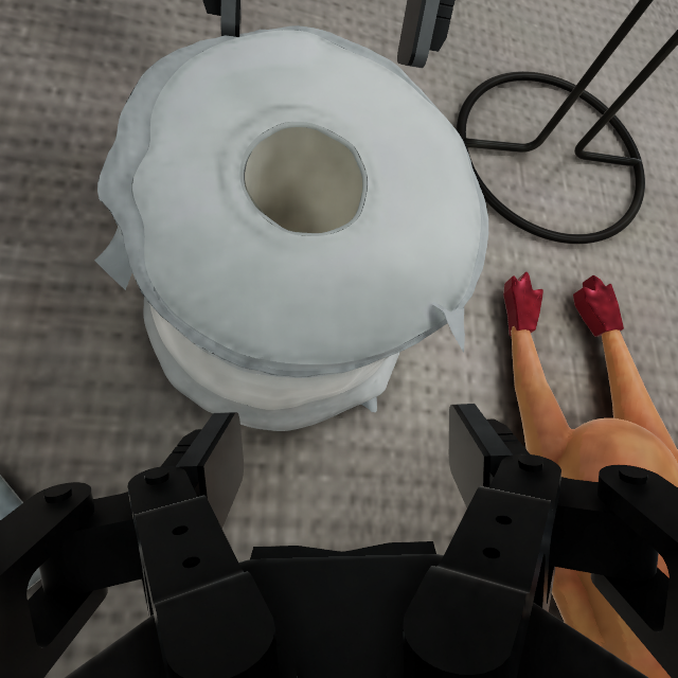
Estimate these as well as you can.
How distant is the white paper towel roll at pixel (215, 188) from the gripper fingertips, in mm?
86 mm

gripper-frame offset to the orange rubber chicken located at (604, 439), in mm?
110 mm to the right, 26 mm down, 58 mm forward

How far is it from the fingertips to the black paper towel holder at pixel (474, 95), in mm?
262 mm

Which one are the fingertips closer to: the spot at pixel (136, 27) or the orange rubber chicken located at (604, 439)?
the orange rubber chicken located at (604, 439)

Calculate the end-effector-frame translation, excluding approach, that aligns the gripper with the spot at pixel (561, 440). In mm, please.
98 mm to the right, 32 mm down

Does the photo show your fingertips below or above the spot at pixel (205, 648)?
above

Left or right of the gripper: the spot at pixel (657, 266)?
right

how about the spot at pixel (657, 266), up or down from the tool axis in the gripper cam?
up

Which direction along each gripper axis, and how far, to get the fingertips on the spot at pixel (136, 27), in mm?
122 mm to the left, 174 mm up, 184 mm forward

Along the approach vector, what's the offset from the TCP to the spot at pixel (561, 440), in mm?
71 mm

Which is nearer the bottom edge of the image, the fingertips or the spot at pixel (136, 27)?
the fingertips

